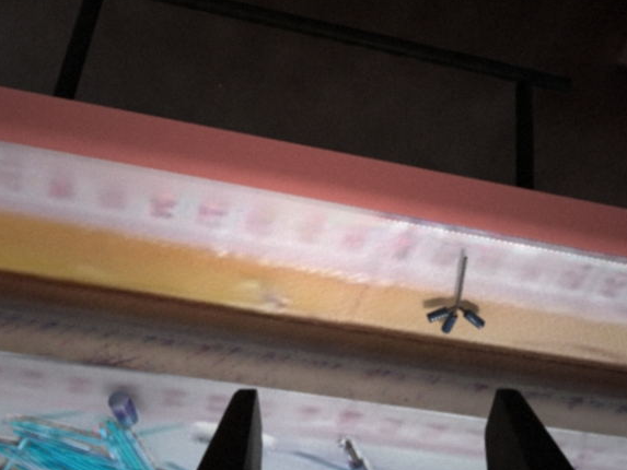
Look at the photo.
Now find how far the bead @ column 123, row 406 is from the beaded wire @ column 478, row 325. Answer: about 81 mm
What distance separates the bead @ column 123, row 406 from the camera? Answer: about 154 mm
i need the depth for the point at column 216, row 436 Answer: about 96 mm
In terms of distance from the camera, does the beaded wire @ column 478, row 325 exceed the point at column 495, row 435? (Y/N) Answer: Y
